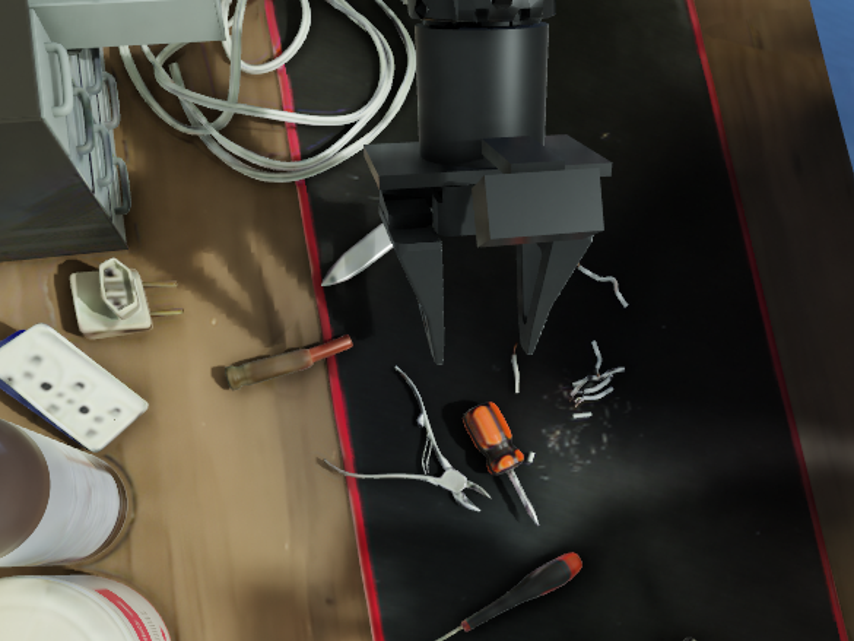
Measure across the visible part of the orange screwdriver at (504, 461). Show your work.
Physical span: about 8.4 cm
Endpoints: (476, 406), (538, 527)
Span in pixels = sqrt((538 - 476)^2 + (527 - 406)^2) = 136 px
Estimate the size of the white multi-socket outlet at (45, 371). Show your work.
Physical span: about 8.2 cm
Endpoints: (1, 340), (126, 429)
Span in pixels = sqrt((126 - 1)^2 + (429 - 340)^2) = 153 px
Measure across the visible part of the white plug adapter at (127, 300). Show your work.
Physical span: about 4.2 cm
Endpoints: (120, 263), (133, 332)
Span in pixels = sqrt((133 - 120)^2 + (332 - 263)^2) = 70 px
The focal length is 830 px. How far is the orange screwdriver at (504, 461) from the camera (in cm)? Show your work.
Depth = focal length * physical span / span in pixels = 830 * 8.4 / 136 = 51.3 cm
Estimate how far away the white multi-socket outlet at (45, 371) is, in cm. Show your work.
Depth = focal length * physical span / span in pixels = 830 * 8.2 / 153 = 44.5 cm
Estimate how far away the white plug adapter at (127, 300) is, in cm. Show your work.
Depth = focal length * physical span / span in pixels = 830 * 4.2 / 70 = 49.8 cm
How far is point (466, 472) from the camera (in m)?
0.52
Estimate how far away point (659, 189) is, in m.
0.57
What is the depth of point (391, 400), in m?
0.52
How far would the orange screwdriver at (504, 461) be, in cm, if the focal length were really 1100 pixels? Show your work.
Depth = focal length * physical span / span in pixels = 1100 * 8.4 / 136 = 67.9 cm
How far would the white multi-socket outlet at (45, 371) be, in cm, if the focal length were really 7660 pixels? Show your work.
Depth = focal length * physical span / span in pixels = 7660 * 8.2 / 153 = 410.5 cm
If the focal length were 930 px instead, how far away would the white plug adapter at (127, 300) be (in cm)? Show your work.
Depth = focal length * physical span / span in pixels = 930 * 4.2 / 70 = 55.8 cm
